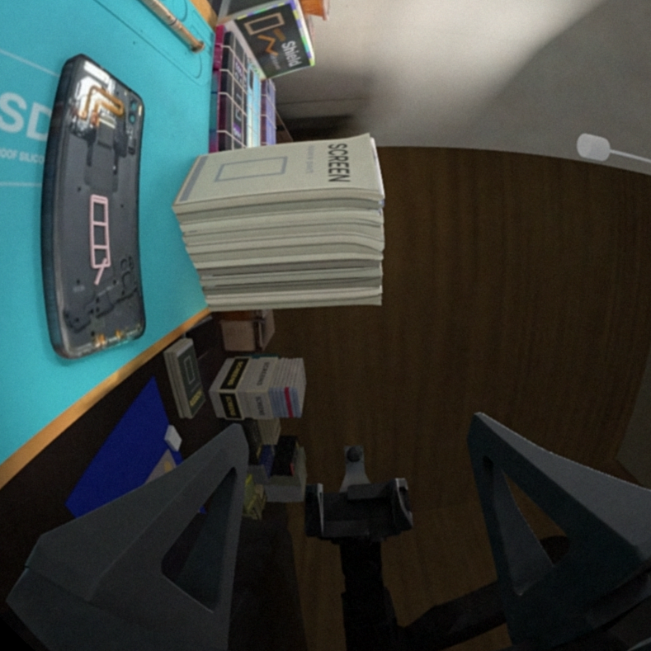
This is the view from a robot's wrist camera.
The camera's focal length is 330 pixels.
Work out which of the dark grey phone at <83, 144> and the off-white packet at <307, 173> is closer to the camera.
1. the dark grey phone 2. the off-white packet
1
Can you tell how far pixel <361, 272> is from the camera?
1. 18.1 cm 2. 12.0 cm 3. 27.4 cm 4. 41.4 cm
3
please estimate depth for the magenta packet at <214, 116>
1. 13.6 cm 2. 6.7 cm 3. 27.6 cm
3
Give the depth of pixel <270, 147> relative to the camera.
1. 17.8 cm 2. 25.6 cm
2
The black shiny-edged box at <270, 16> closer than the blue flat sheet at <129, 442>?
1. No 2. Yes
2
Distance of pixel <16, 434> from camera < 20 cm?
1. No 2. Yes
2
